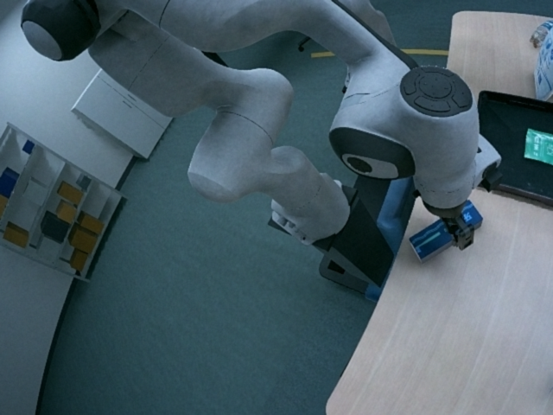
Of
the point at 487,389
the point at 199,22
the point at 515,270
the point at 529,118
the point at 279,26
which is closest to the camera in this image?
the point at 199,22

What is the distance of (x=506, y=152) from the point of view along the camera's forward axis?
0.50 m

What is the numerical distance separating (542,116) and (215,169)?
0.77 m

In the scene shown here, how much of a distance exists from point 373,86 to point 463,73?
618 millimetres

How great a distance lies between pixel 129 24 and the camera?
0.910 ft

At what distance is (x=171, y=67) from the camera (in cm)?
33.0

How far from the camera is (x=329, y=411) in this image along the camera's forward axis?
484mm

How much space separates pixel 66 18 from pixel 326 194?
21.46 inches

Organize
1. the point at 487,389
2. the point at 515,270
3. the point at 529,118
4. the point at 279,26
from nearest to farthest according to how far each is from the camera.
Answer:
the point at 279,26 → the point at 487,389 → the point at 515,270 → the point at 529,118

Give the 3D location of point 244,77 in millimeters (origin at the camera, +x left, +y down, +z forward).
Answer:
(49, -200, 405)

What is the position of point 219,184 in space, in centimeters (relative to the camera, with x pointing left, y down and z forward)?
(8.3, -3.3, 40.4)

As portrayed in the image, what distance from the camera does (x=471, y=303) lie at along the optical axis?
0.44 metres

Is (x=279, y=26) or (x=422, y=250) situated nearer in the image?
(x=279, y=26)

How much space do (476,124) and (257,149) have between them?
30.3cm

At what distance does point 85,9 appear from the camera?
0.593 feet

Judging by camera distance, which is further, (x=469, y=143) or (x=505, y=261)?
(x=505, y=261)

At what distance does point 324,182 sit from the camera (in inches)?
23.62

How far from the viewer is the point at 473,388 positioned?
1.183ft

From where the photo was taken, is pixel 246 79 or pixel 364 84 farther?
pixel 246 79

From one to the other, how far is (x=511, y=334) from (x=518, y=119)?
0.50 meters

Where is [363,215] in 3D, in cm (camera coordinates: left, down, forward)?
(-23.0, 2.2, 72.9)

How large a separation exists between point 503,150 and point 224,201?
62.8cm

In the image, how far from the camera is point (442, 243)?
48.6 centimetres
